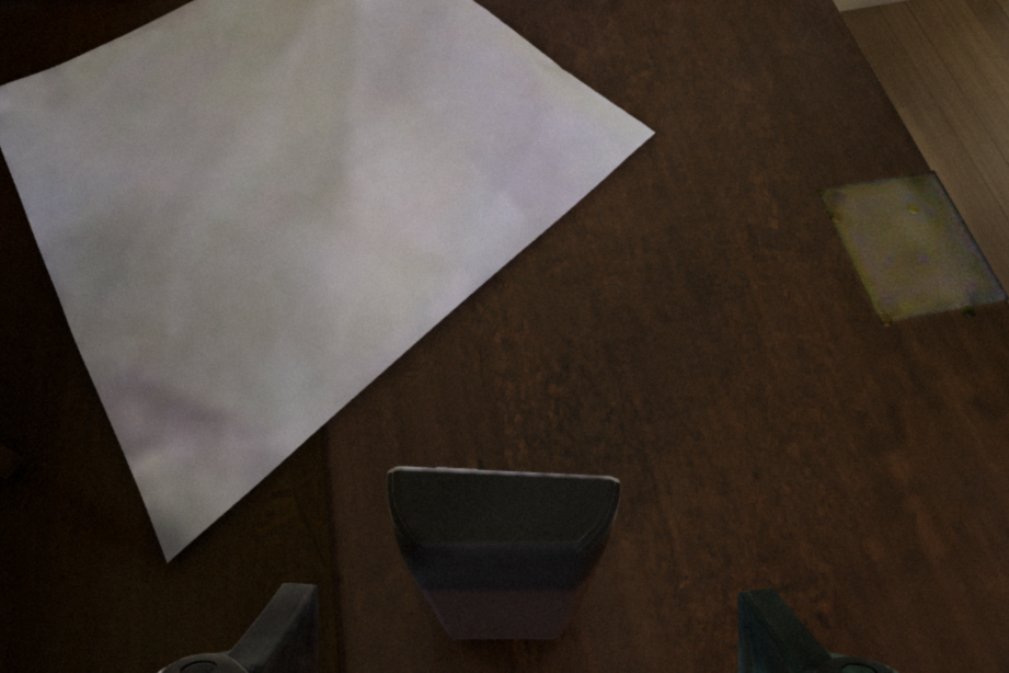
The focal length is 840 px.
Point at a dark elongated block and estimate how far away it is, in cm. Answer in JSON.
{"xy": [469, 544], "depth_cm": 18.8}
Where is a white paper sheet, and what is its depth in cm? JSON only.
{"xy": [216, 208], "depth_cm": 42.9}
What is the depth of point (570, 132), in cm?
45.9
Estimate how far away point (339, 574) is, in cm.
33.6
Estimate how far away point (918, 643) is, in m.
0.326
